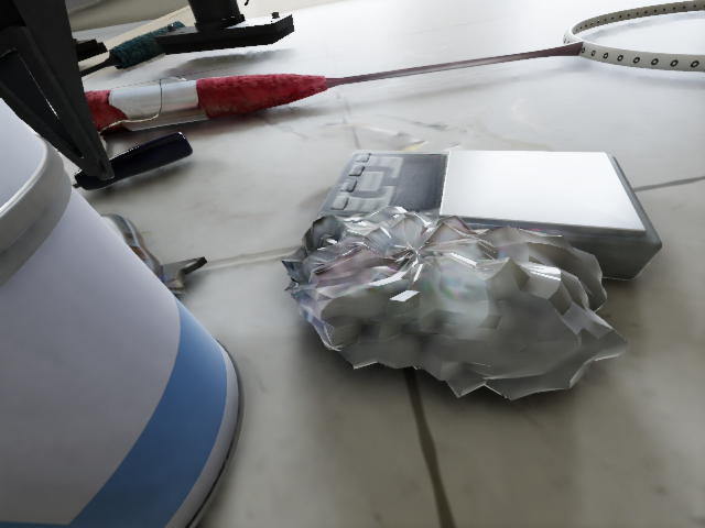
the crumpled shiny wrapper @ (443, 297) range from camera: 0.073 m
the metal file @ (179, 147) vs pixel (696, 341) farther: The metal file @ (179, 147)
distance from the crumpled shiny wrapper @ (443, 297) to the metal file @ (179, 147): 0.210 m
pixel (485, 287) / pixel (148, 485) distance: 0.082 m
